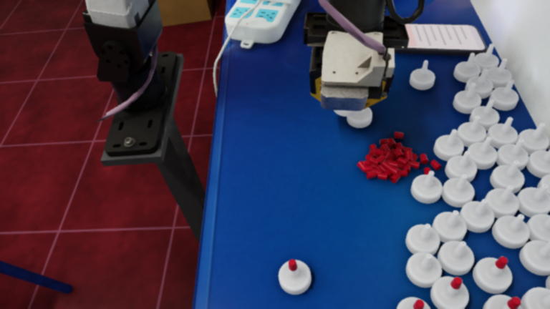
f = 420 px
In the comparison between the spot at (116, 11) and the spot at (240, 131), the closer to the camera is the spot at (116, 11).
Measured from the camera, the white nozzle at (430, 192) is forty-five centimetres away.
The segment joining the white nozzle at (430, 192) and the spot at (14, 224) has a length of one hundred forty-eight centimetres.
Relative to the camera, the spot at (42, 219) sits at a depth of one hundred forty-five centimetres.
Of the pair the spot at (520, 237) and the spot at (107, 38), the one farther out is the spot at (107, 38).
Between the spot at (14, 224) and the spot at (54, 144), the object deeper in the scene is the spot at (54, 144).
